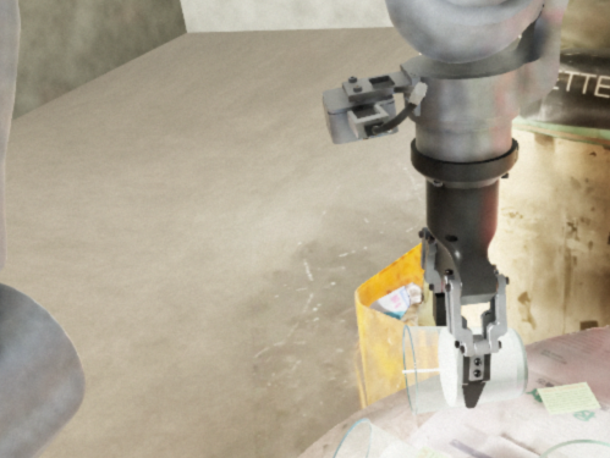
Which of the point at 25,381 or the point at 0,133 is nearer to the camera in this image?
the point at 0,133

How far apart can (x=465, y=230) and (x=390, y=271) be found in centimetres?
98.4

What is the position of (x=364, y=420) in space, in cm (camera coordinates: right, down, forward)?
(4.4, 14.1, 55.0)

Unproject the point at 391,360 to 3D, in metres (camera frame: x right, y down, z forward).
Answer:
(0.159, 0.241, 1.367)

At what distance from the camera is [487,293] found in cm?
49.3

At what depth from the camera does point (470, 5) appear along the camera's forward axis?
40.9cm

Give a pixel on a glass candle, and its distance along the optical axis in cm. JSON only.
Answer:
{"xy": [435, 388], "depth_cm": 54.5}

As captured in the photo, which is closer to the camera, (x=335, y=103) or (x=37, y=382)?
(x=335, y=103)

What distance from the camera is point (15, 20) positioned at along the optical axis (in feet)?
1.531

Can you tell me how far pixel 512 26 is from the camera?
1.382 ft

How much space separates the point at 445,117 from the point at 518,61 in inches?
2.36

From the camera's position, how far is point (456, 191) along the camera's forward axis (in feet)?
1.582

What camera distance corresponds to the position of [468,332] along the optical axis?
0.501 meters

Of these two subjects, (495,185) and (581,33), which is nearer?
(495,185)

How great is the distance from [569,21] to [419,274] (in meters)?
0.786

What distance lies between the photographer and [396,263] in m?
1.480

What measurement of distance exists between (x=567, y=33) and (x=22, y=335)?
655 millimetres

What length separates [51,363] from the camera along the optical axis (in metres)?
0.556
